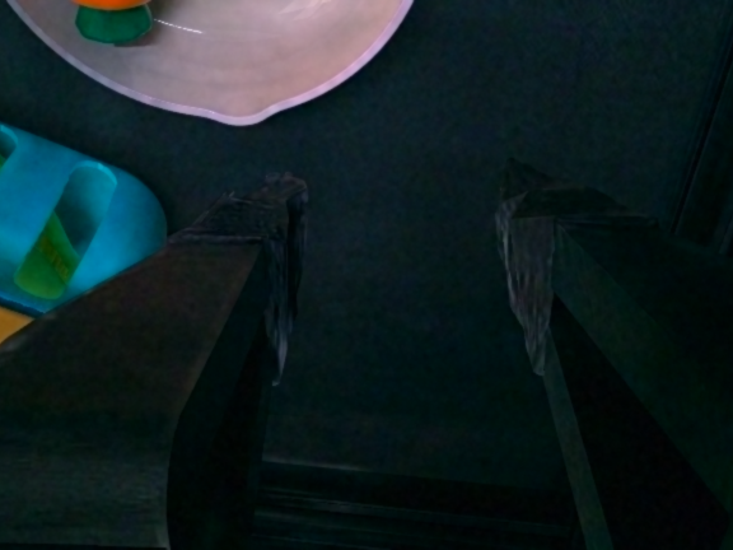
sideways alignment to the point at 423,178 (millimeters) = 20 to the right
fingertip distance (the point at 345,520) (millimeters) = 305
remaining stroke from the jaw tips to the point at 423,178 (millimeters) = 142
